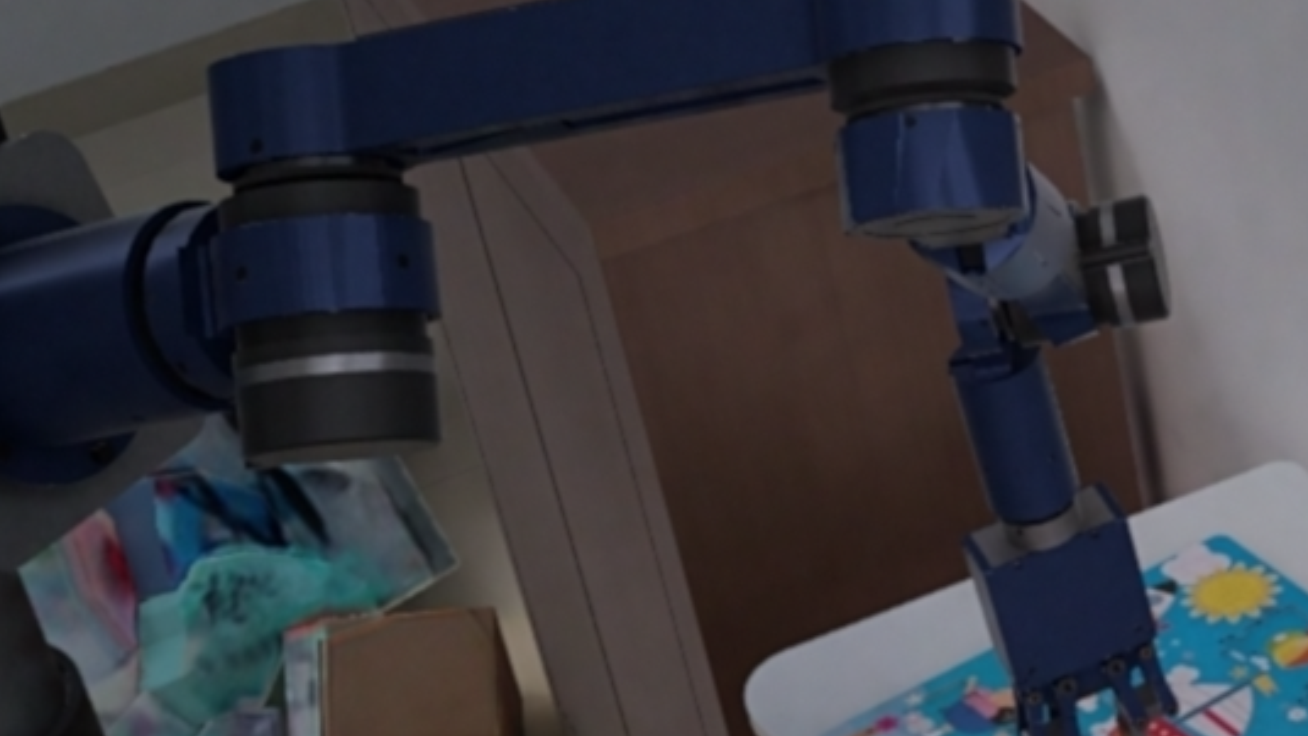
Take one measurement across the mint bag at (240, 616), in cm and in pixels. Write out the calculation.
Real size ≈ 13.2 cm
Opposite edges: (200, 560), (278, 667)
Size in pixels = √((278 − 200)² + (667 − 560)²) = 132 px
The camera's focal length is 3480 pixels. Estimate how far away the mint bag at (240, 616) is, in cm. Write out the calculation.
Distance = focal length × real size ÷ size in pixels = 3480 × 13.2 ÷ 132 = 348.0 cm
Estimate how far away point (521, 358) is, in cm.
276.0
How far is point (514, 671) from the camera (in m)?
3.59
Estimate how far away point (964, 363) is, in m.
1.75
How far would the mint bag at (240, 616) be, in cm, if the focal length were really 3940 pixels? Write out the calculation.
Distance = focal length × real size ÷ size in pixels = 3940 × 13.2 ÷ 132 = 394.0 cm
